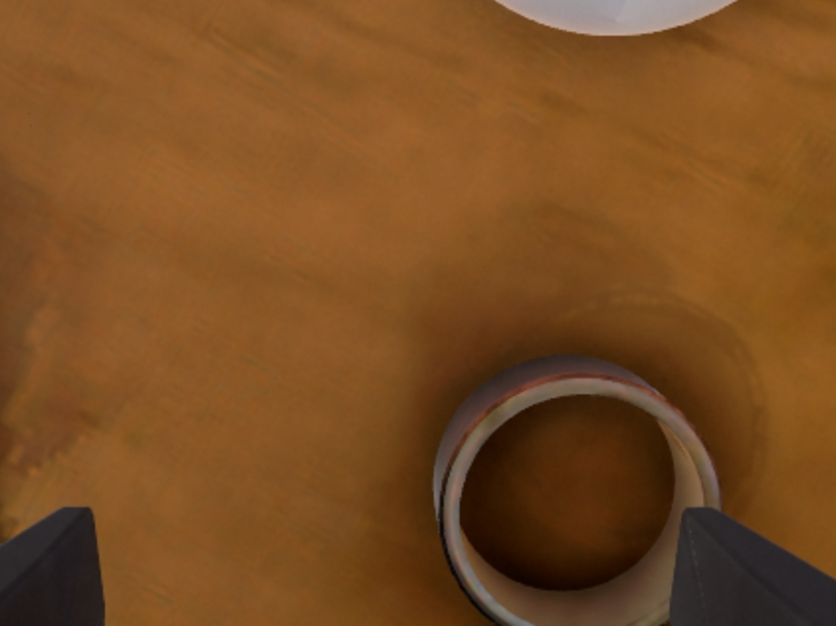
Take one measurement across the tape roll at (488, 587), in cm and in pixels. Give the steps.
Real size: about 4.3 cm
Edge pixels: (433, 490), (722, 490)
Size in the image = 722 - 433 = 289 px
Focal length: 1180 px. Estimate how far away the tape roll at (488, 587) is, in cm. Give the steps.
Depth = focal length * real size / size in the image = 1180 * 4.3 / 289 = 17.6 cm
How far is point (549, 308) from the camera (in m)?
0.19
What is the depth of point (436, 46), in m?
0.19
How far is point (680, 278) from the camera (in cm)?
19.0
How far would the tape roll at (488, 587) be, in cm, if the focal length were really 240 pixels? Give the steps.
Depth = focal length * real size / size in the image = 240 * 4.3 / 289 = 3.6 cm
